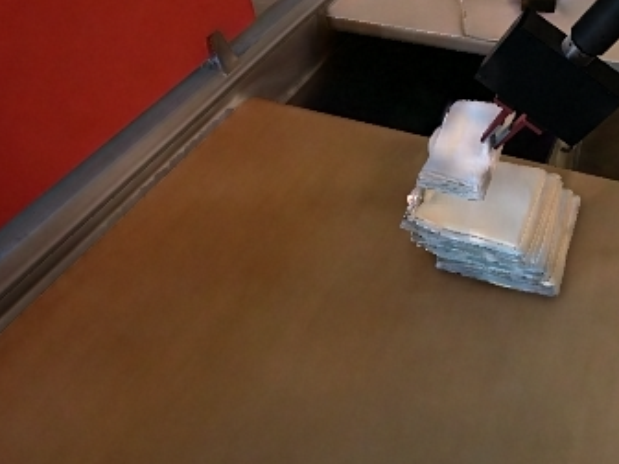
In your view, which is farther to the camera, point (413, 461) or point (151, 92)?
point (151, 92)

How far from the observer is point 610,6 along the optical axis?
0.501m

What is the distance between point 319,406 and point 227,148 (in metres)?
0.534

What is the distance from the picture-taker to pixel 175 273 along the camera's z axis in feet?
3.030

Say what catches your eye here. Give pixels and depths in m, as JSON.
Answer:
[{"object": "folded white towel", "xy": [454, 150], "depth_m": 0.733}]

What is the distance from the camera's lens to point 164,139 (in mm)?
1101

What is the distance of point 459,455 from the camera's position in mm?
666

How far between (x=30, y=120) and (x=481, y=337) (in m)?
0.702

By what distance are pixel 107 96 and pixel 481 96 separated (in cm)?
72.9

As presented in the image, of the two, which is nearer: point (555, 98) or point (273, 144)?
point (555, 98)

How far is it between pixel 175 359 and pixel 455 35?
849 millimetres

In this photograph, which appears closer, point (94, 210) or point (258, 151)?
point (94, 210)

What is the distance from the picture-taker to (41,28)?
87.7cm

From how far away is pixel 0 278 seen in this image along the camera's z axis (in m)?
0.929

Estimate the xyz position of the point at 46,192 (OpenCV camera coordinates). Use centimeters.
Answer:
(-40.6, -7.4, 101.8)

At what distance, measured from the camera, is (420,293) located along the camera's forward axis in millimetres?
812

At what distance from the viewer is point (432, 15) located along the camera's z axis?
128.8cm

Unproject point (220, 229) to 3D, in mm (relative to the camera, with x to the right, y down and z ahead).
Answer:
(-132, -13, 967)
